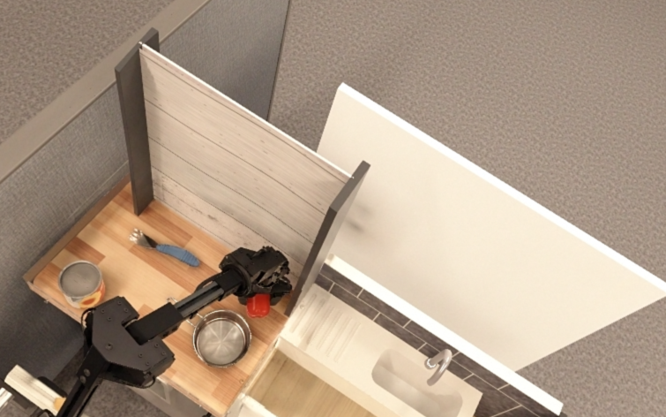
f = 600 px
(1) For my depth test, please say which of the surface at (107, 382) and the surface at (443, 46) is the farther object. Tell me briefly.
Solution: The surface at (443, 46) is the more distant one.
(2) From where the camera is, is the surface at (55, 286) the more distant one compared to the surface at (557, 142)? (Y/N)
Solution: N
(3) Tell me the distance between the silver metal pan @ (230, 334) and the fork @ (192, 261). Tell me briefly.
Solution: About 14.8 cm, straight-line.
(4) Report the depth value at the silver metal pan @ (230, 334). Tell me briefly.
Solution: Close to 104.5 cm.
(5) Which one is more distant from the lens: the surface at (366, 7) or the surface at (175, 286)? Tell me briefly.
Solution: It's the surface at (366, 7).
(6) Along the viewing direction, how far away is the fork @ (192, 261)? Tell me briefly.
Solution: 108.2 cm from the camera.
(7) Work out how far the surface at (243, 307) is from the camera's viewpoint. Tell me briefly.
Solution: Estimated at 107.5 cm.
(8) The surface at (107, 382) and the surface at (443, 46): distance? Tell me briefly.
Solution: ~169.7 cm
